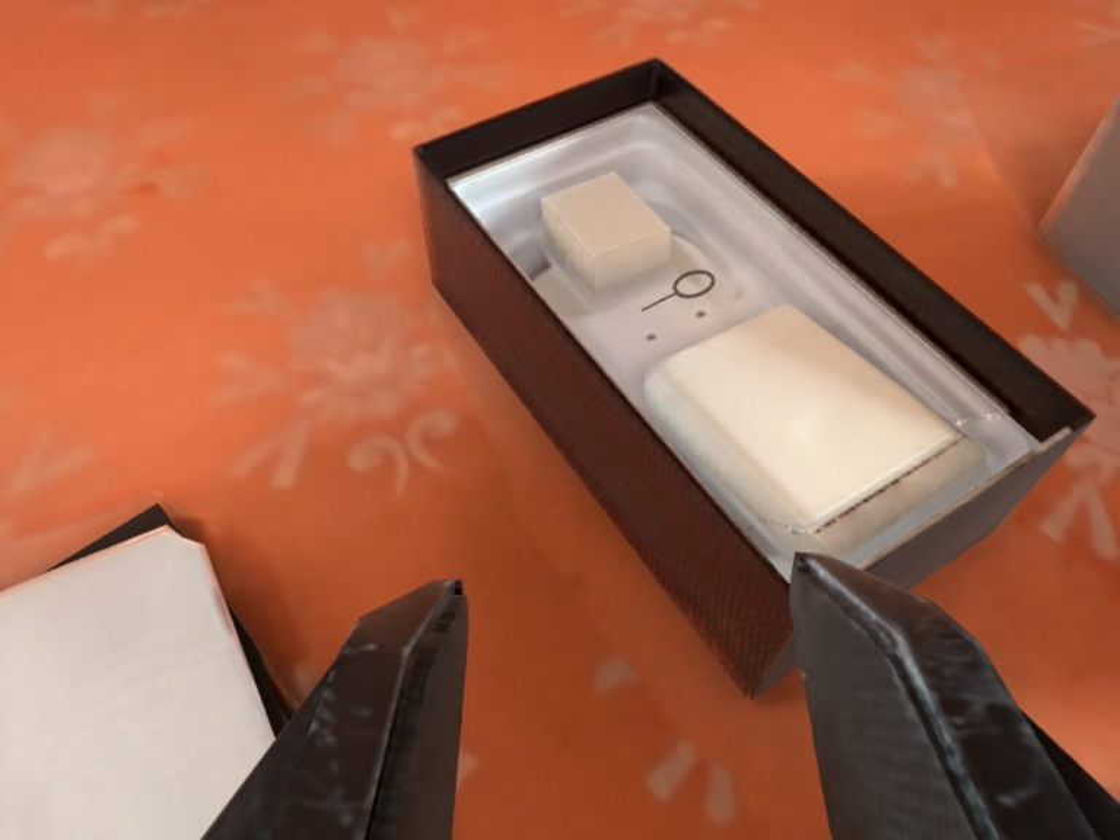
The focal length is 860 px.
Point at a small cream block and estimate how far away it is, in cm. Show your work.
Location: (635, 239)
Opposite edges: (588, 181), (626, 282)
Apparent span = √((626 - 588)² + (282 - 181)²) = 108 px
Real span ≈ 3.6 cm
Distance = focal length × real span / apparent span = 860 × 3.6 / 108 = 28.7 cm
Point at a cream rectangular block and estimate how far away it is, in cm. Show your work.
Location: (785, 372)
Opposite edges: (724, 331), (904, 519)
Apparent span = √((904 - 724)² + (519 - 331)²) = 260 px
Real span ≈ 7.1 cm
Distance = focal length × real span / apparent span = 860 × 7.1 / 260 = 23.5 cm
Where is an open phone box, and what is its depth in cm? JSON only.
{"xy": [645, 467], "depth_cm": 21.7}
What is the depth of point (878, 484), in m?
0.216
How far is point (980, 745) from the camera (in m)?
0.060
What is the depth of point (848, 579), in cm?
8.7
